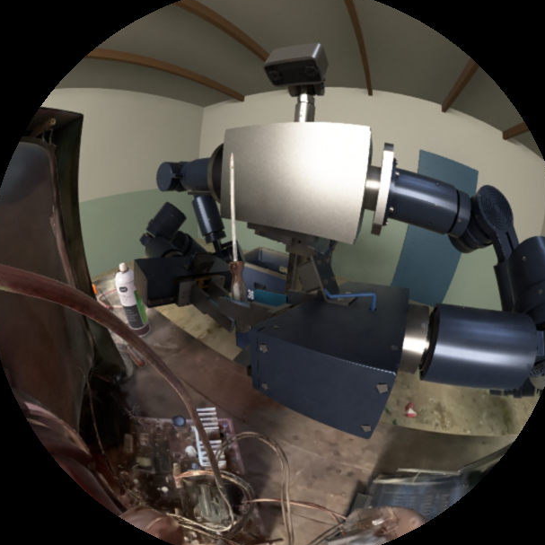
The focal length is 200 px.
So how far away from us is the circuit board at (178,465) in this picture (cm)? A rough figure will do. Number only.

16

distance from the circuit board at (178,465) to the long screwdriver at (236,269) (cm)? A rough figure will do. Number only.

28

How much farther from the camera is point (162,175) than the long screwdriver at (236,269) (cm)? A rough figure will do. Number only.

27

